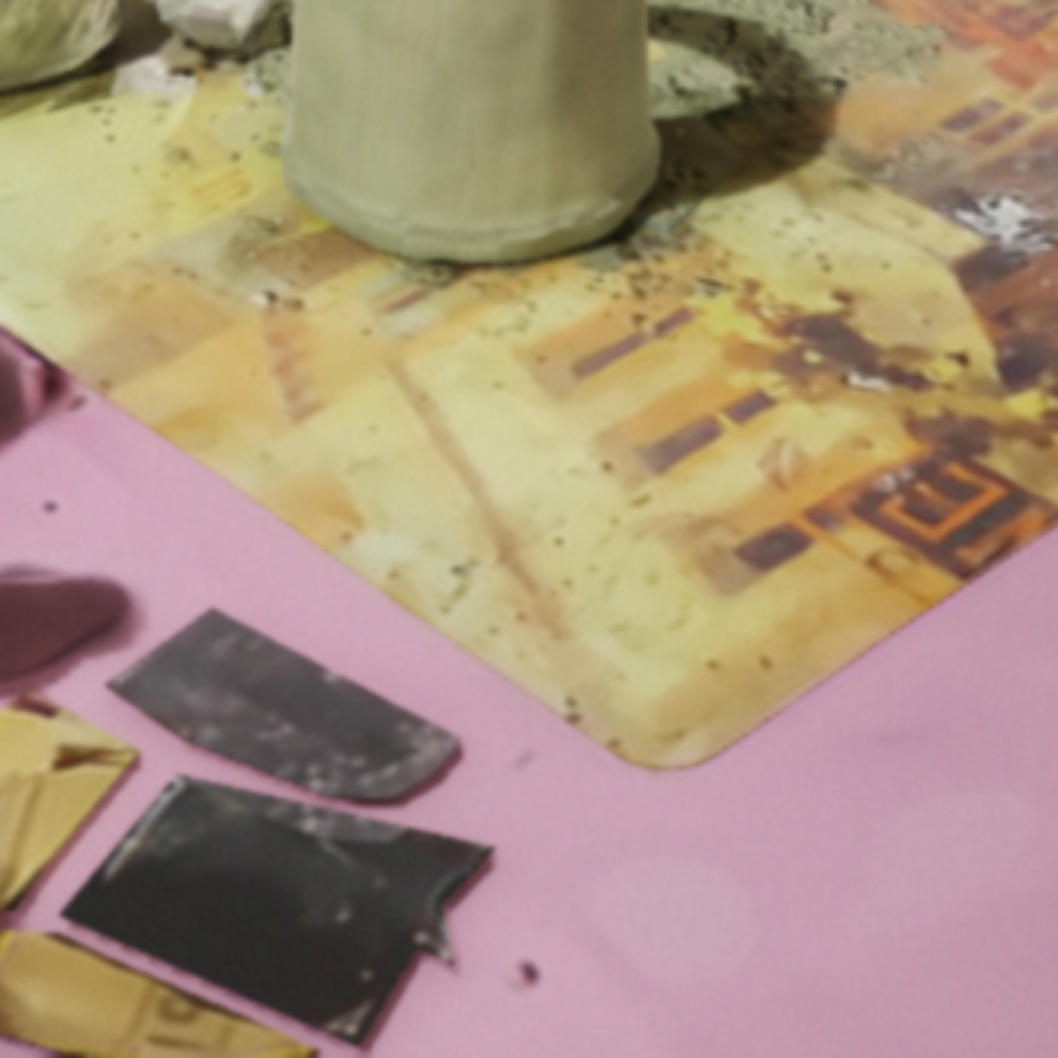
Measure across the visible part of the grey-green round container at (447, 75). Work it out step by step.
Real size ≈ 6.9 cm
Opposite edges: (294, 4), (646, 4)
Size in the image = 646 - 294 = 352 px
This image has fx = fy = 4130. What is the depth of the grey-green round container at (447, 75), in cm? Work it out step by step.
Distance from the camera = focal length * real size / size in the image = 4130 * 6.9 / 352 = 81.0 cm
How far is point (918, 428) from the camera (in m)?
0.766
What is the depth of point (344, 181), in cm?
82.0
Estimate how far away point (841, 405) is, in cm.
77.2
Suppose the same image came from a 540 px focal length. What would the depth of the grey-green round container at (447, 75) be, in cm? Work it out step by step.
Distance from the camera = focal length * real size / size in the image = 540 * 6.9 / 352 = 10.6 cm
